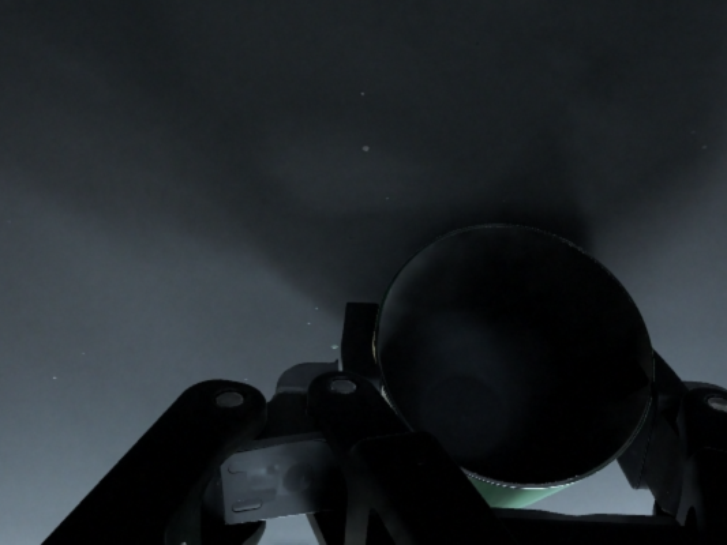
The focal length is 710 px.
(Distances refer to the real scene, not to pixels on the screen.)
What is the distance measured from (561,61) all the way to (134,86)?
7.2cm

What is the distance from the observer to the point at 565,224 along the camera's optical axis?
0.513 ft

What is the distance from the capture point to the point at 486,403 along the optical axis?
0.607 feet

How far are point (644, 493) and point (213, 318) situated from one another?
23.1 centimetres

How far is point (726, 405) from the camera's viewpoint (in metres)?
0.123

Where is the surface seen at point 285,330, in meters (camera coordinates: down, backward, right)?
(0.016, -0.195, -0.021)

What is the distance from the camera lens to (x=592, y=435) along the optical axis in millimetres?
158

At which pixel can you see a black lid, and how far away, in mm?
[521,339], 184 mm

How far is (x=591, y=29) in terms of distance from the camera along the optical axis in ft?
0.374

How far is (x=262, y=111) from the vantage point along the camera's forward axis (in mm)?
127

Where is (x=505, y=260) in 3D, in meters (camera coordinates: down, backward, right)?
(-0.003, -0.161, 0.032)

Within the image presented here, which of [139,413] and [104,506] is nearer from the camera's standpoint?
[104,506]

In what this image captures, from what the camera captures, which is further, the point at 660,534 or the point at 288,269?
the point at 288,269

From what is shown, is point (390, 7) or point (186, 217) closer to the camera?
point (390, 7)

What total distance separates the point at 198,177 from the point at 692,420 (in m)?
0.100

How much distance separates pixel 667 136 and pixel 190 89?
87 mm

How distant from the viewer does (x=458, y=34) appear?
0.114m

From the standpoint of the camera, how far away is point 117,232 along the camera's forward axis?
15.7 centimetres
